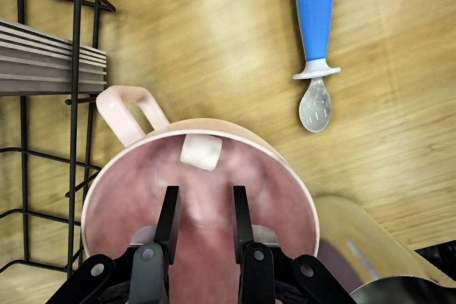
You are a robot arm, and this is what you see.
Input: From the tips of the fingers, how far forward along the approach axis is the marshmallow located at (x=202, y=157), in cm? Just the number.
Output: 3.2
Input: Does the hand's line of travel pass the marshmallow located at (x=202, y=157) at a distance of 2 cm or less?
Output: Yes.
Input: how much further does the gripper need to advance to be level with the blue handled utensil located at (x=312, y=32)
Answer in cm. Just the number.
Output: 7.3
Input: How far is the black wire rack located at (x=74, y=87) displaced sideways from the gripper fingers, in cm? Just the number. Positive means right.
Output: -7.9
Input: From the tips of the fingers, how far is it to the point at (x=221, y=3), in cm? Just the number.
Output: 14.3
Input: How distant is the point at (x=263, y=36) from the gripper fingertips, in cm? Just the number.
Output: 13.0
